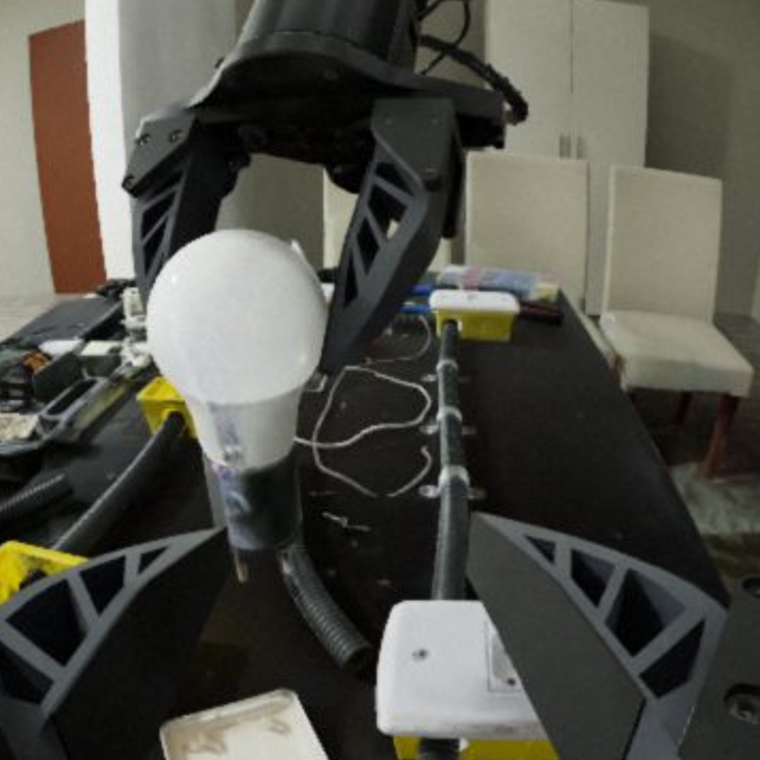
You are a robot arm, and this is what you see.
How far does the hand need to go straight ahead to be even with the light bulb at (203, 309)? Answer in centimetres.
4.7 cm

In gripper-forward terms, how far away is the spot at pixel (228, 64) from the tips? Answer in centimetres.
9.0 cm

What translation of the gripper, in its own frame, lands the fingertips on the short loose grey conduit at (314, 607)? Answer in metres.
left by 0.017 m, down by 0.129 m, forward by 0.171 m

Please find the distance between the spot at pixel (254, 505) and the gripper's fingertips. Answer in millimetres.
81 mm

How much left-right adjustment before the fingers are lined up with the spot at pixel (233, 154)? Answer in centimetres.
left by 4.3 cm

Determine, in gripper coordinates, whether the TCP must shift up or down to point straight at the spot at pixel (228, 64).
up

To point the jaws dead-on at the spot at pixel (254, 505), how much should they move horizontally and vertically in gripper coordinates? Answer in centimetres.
left by 3.1 cm, down by 2.1 cm

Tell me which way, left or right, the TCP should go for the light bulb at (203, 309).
left

